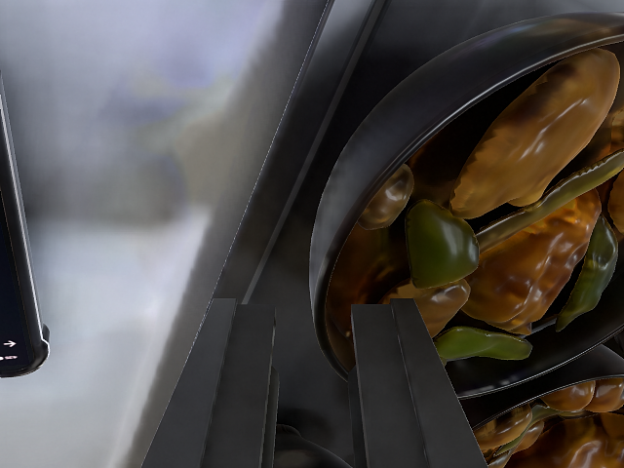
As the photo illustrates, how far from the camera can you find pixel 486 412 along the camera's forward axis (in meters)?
0.17

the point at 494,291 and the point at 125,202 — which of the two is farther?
the point at 125,202

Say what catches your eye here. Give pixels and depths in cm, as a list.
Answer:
- food (448, 342): 12.5 cm

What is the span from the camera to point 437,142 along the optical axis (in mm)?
98

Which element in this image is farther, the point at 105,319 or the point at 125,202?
the point at 105,319

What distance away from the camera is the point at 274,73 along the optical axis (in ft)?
0.42

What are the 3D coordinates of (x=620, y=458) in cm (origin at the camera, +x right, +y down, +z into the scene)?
(12.6, 9.2, 20.3)

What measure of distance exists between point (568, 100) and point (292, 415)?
205 mm

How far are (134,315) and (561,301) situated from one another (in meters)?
0.14

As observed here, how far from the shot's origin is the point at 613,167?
0.10 metres

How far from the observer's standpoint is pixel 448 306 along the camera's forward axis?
4.23 inches

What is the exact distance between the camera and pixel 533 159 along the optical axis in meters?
0.08

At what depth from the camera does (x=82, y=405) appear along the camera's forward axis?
0.20 m

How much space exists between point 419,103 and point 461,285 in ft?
0.14

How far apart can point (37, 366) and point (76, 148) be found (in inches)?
3.02

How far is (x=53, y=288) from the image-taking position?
0.15 metres

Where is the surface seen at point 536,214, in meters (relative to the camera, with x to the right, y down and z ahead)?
(0.048, -0.004, 0.107)

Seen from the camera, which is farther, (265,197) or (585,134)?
(265,197)
